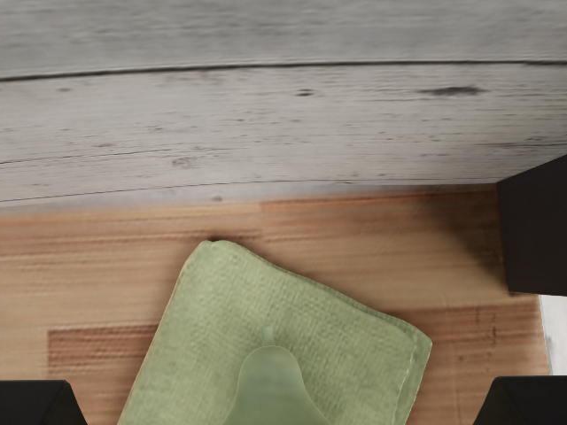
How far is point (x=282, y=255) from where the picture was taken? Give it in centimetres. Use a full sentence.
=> The z-distance from the camera to point (x=282, y=255) is 19.7 cm.
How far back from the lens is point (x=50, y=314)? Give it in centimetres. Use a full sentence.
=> The distance between the lens and point (x=50, y=314) is 19.1 cm.
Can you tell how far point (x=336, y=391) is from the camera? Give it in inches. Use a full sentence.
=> Point (x=336, y=391) is at a depth of 7.2 in.
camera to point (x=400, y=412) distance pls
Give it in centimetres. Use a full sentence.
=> Point (x=400, y=412) is at a depth of 18.4 cm.
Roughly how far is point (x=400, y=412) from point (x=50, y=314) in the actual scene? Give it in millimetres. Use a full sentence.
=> The distance from point (x=400, y=412) to point (x=50, y=314) is 145 mm.
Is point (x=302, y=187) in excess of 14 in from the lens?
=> No.
